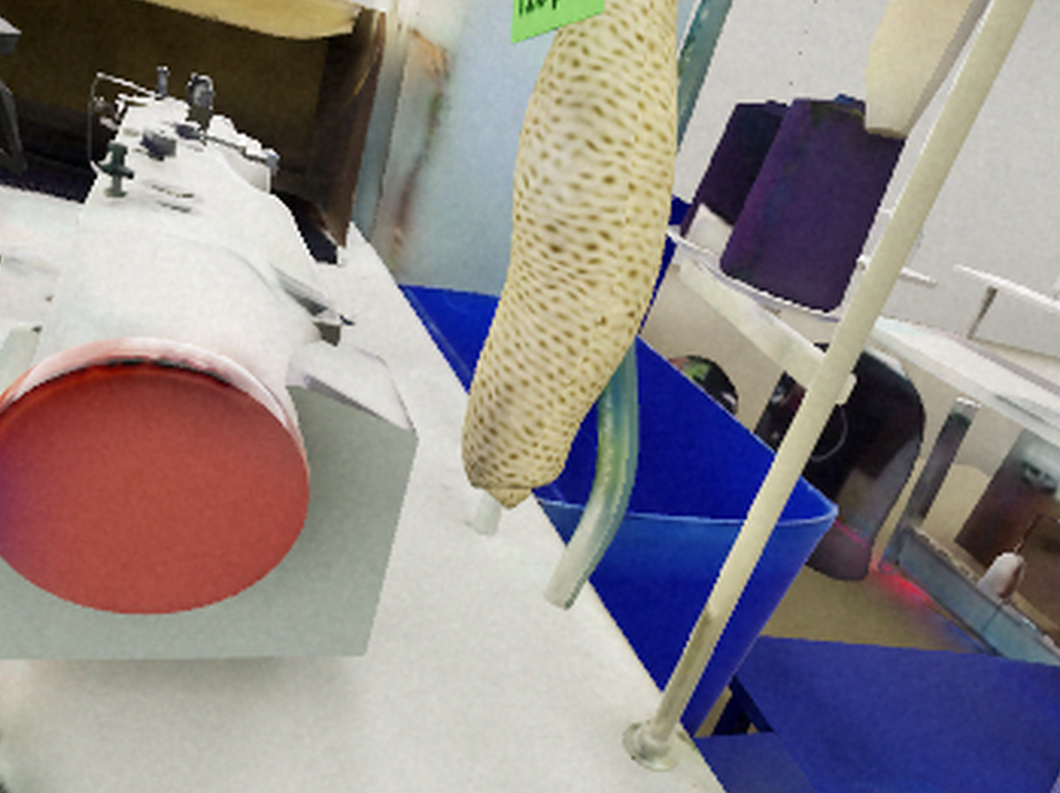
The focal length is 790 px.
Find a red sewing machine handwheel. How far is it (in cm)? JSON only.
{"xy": [174, 508], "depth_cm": 35.8}
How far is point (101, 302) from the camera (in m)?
0.38
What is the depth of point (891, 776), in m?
1.24
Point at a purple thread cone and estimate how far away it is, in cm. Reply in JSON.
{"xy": [812, 153], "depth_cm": 47.2}
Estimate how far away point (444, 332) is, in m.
1.54
